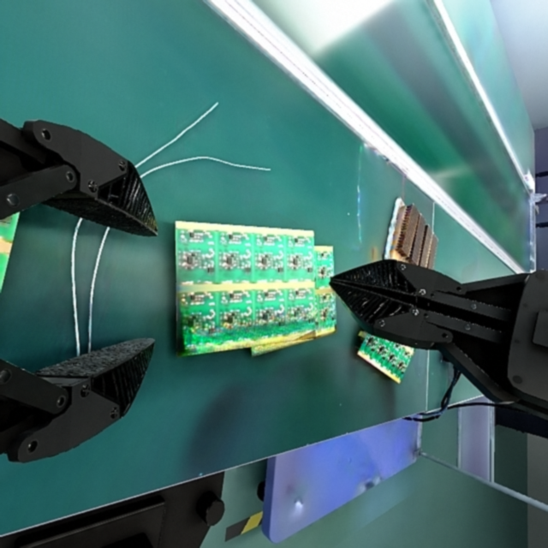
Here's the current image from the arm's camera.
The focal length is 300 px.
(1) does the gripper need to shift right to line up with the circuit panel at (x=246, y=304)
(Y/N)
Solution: Y
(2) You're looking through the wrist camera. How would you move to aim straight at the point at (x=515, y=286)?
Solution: Right: 24.4 cm / up: 0.0 cm
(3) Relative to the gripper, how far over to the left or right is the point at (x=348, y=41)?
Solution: Right: 15.9 cm
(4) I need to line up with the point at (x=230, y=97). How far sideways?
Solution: Right: 3.3 cm
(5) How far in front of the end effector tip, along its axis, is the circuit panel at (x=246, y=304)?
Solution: About 5.1 cm
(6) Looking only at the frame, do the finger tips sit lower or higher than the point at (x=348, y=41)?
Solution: Lower
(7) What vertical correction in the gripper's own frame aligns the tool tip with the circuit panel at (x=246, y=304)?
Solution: Down: 1.4 cm
